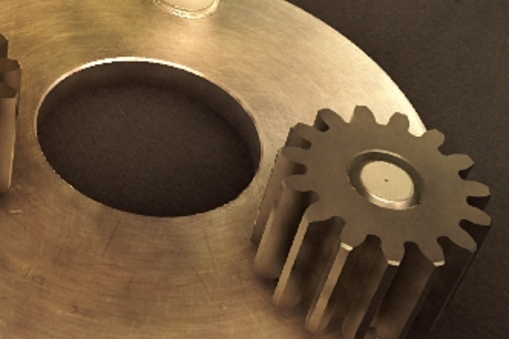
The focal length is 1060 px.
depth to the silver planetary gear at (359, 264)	7.7 inches
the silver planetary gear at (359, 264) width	1.6 inches
